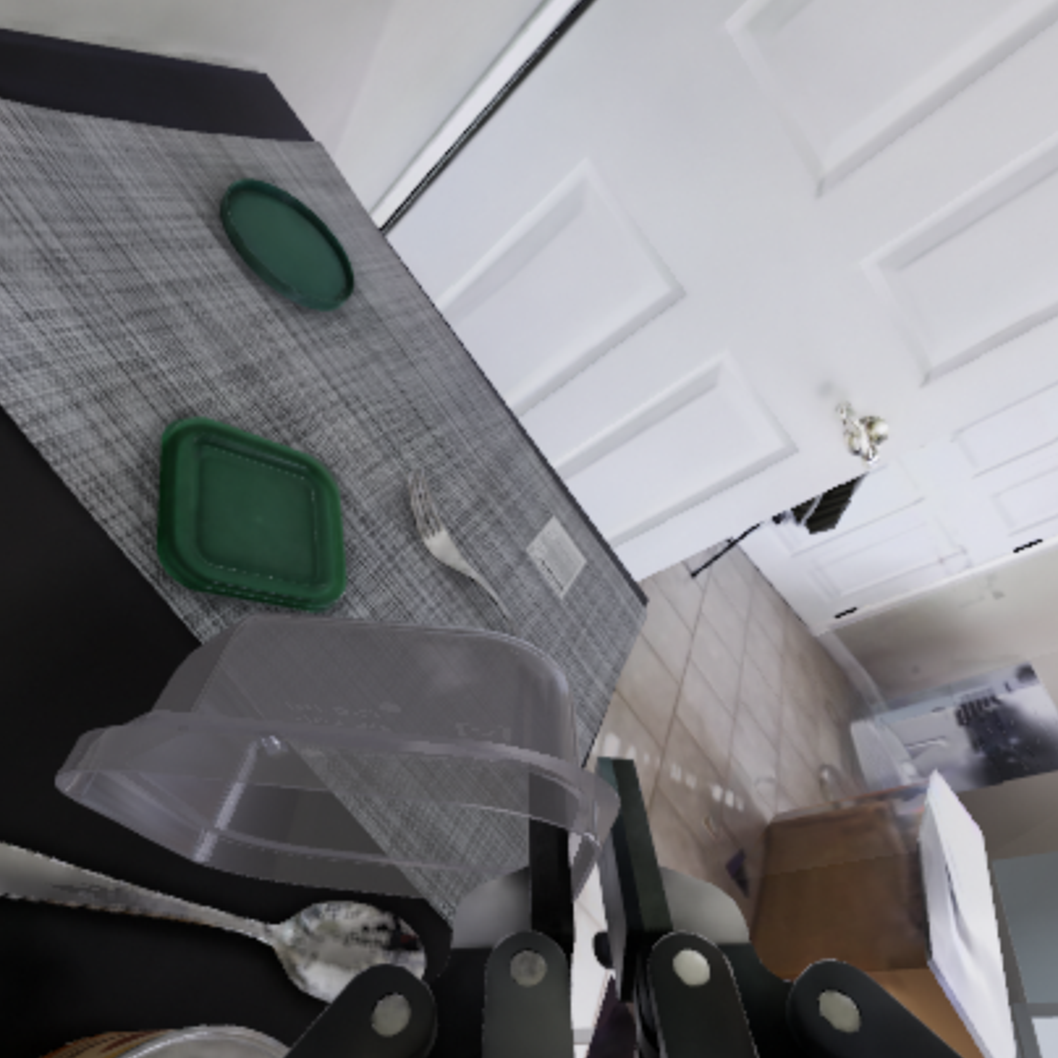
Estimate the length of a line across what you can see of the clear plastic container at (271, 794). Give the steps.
Physical span ~ 7.1 cm
Edges: (110, 727), (601, 779)
Apparent span = sqrt((601 - 110)**2 + (779 - 727)**2) = 494 px
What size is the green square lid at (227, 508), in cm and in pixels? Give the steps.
Physical span ~ 8.6 cm
Edges: (160, 497), (342, 529)
Apparent span = sqrt((342 - 160)**2 + (529 - 497)**2) = 185 px
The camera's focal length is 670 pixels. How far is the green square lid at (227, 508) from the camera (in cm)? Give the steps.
Distance = focal length * physical span / apparent span = 670 * 8.6 / 185 = 31.1 cm
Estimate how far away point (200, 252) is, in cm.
36.1
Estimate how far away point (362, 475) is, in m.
0.382
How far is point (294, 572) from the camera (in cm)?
31.5
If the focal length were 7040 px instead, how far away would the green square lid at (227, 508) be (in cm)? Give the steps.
Distance = focal length * physical span / apparent span = 7040 * 8.6 / 185 = 327.3 cm
